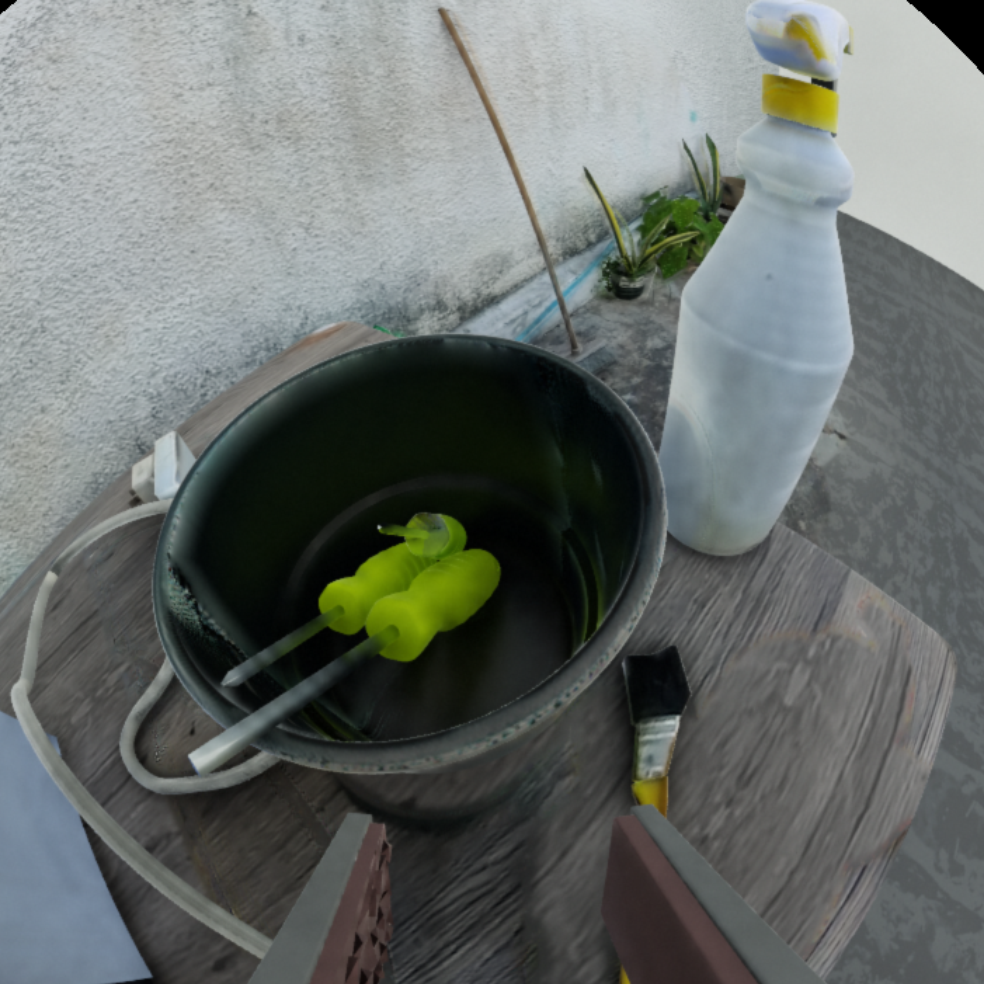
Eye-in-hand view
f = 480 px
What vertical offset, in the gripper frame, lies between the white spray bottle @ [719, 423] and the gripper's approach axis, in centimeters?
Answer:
up: 10.6
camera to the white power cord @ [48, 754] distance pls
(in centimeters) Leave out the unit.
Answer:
12.7
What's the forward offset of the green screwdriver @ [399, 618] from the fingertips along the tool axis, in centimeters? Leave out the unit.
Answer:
9.9
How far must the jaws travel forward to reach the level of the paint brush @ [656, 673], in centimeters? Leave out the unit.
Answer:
15.3
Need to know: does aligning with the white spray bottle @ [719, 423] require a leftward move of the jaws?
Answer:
No
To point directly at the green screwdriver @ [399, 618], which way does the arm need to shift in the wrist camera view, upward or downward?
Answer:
up
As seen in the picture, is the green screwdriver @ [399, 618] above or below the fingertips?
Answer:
Above
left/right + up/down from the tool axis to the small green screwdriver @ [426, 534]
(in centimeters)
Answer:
left: 1.9, then up: 5.9
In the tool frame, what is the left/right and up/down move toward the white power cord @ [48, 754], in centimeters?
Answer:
left: 16.9, then down: 3.1
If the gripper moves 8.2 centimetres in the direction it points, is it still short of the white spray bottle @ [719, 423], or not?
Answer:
Yes
